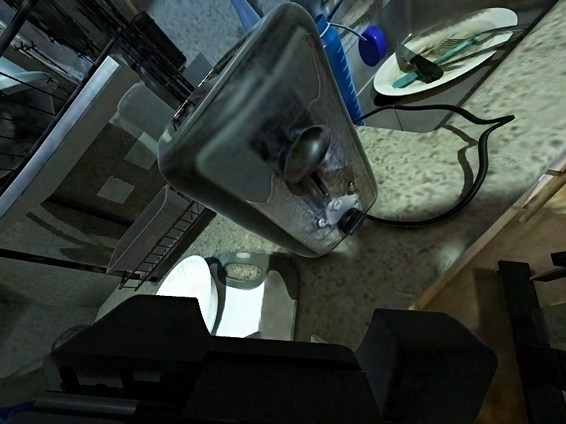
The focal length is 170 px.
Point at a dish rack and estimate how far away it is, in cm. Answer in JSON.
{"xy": [103, 93], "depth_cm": 25.6}
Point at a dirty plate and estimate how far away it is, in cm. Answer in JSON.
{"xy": [472, 25], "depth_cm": 42.1}
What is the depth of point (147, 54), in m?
0.263
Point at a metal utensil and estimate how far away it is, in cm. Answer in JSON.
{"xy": [502, 45], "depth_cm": 33.6}
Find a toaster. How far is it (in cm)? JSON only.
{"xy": [318, 175], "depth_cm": 12.7}
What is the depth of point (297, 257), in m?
0.237
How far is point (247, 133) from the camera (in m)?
0.087
